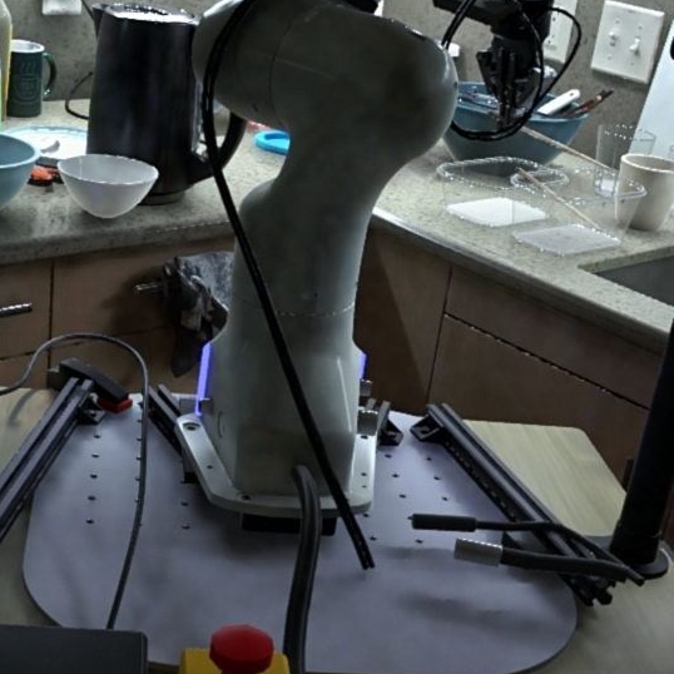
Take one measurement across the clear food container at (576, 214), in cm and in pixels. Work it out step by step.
Physical span ≈ 17.2 cm
Edges: (512, 212), (634, 209)
Apparent span = √((634 − 512)² + (212 − 209)²) = 122 px
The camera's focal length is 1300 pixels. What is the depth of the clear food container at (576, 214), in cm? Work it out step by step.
Depth = focal length × physical span / apparent span = 1300 × 17.2 / 122 = 183.3 cm
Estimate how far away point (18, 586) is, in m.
0.99
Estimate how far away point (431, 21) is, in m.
2.49
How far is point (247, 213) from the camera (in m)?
1.09
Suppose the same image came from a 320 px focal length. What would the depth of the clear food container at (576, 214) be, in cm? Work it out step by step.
Depth = focal length × physical span / apparent span = 320 × 17.2 / 122 = 45.1 cm
